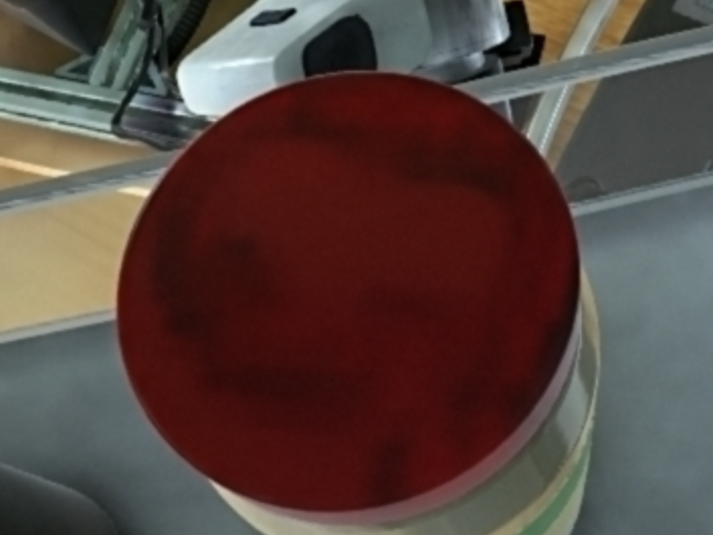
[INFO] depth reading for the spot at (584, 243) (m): 0.287
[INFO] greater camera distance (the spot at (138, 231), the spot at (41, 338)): spot at (41, 338)
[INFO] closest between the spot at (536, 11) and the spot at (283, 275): spot at (283, 275)
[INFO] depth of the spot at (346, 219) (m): 0.132
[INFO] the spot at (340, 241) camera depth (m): 0.131
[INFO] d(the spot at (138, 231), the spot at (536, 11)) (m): 1.685
